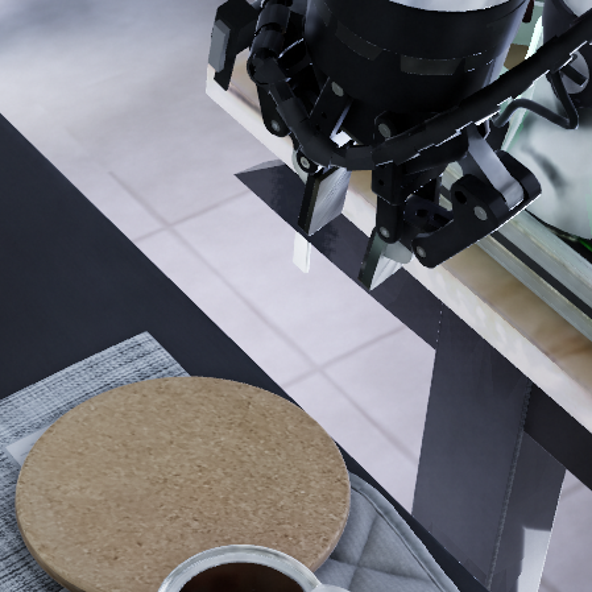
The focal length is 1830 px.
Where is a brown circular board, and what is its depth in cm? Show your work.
Position in the image: (174, 471)
Opposite edges: (21, 533), (337, 446)
Size in pixels = sqrt((337 - 21)**2 + (533 - 446)**2) = 328 px
Actual size ~ 18.4 cm
Distance from the camera = focal length * actual size / size in pixels = 1830 * 18.4 / 328 = 102.7 cm
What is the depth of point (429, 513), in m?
1.356
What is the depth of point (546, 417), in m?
1.193
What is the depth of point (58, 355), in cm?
109.9
